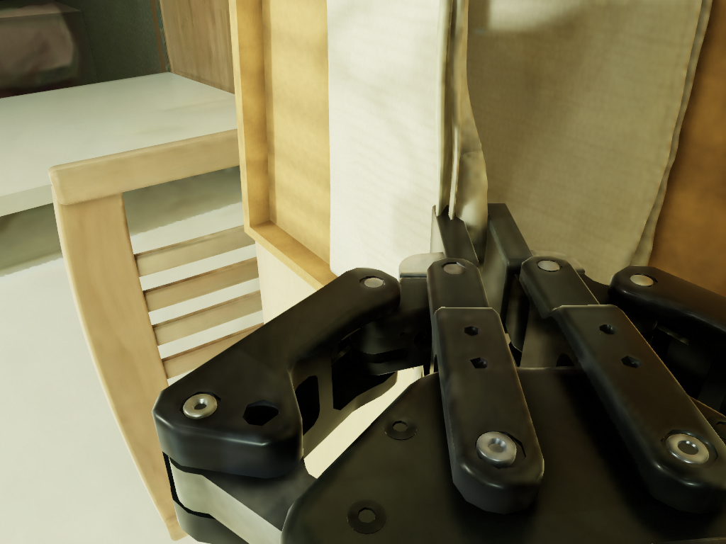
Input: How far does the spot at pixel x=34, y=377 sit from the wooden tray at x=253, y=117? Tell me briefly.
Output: About 89.7 centimeters apart.
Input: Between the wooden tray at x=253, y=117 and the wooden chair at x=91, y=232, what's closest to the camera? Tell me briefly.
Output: The wooden tray sits closer.
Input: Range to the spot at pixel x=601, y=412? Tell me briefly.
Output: I'd estimate 9.0 centimeters.
